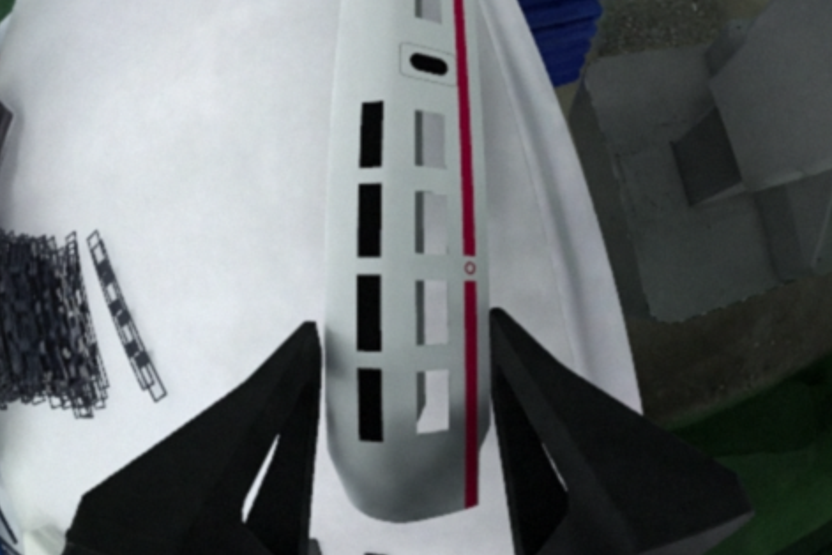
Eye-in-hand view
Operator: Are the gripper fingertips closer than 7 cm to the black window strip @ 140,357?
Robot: no
